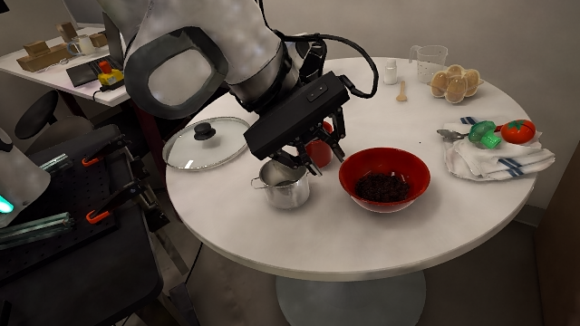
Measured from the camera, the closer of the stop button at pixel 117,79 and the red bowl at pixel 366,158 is the red bowl.
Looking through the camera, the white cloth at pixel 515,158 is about 0.626 m away.
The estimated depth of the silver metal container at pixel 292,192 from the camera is 0.601 m.
